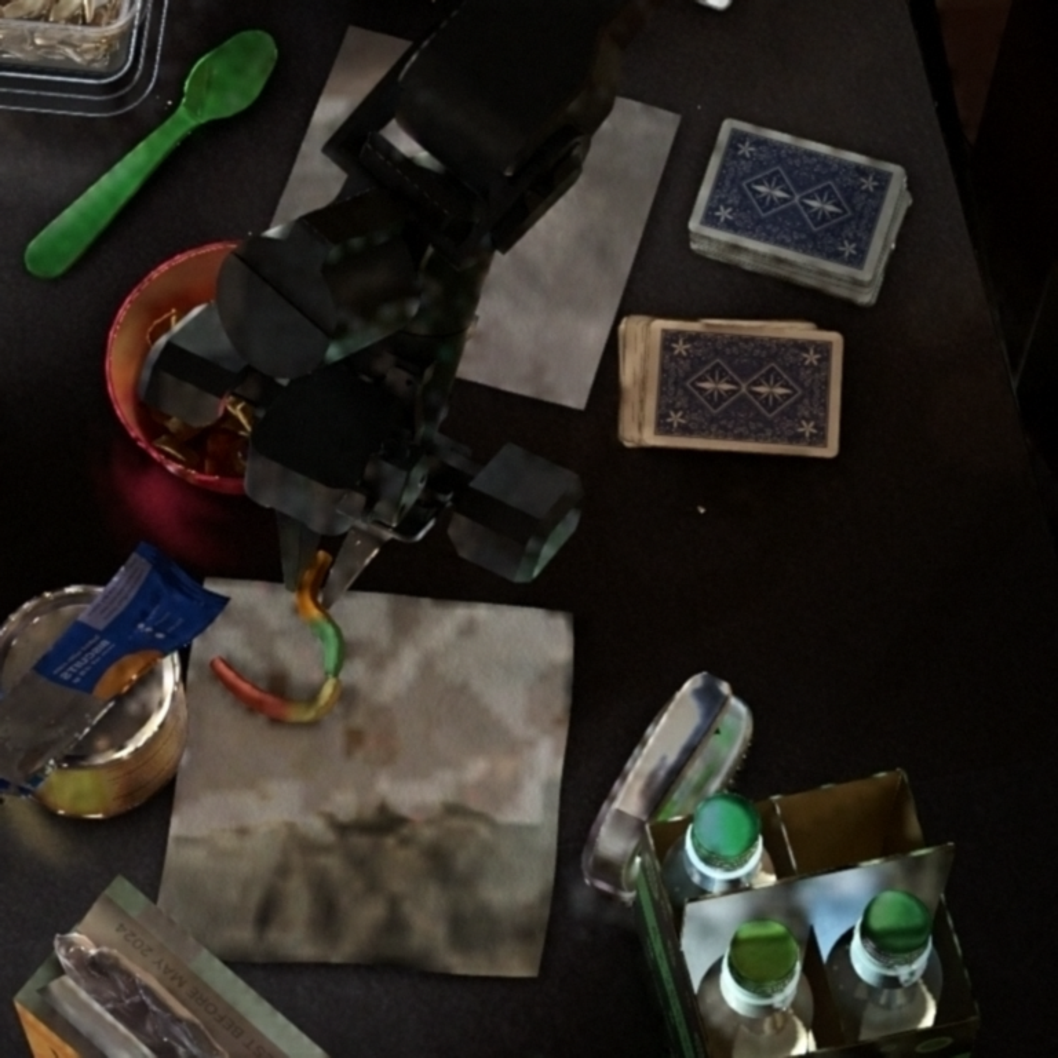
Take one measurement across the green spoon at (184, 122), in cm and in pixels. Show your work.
Actual size ≈ 16.2 cm
Edge pixels: (33, 274), (271, 36)
Size in the image = √((271 − 33)² + (274 − 36)²) = 337 px
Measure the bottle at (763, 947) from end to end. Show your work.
Actual size ≈ 2.9 cm
Edge pixels: (763, 919), (763, 994)
Size in the image = 994 − 919 = 75 px
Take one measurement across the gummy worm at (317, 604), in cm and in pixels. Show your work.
Actual size ≈ 5.2 cm
Edge pixels: (311, 562), (329, 677)
Size in the image = √((329 − 311)² + (677 − 562)²) = 116 px
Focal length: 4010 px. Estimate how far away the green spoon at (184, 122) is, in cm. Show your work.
Distance = focal length × actual size / size in the image = 4010 × 16.2 / 337 = 192.8 cm
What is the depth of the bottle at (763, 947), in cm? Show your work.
Distance = focal length × actual size / size in the image = 4010 × 2.9 / 75 = 155.1 cm
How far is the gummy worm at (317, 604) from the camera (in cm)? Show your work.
Distance = focal length × actual size / size in the image = 4010 × 5.2 / 116 = 179.8 cm
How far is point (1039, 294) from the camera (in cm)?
238.6
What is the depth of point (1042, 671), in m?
1.78
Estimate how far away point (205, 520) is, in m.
1.80
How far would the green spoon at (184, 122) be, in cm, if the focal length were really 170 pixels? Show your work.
Distance = focal length × actual size / size in the image = 170 × 16.2 / 337 = 8.2 cm
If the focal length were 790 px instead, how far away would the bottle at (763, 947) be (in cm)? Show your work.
Distance = focal length × actual size / size in the image = 790 × 2.9 / 75 = 30.5 cm
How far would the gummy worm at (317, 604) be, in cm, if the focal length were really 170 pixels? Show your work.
Distance = focal length × actual size / size in the image = 170 × 5.2 / 116 = 7.6 cm
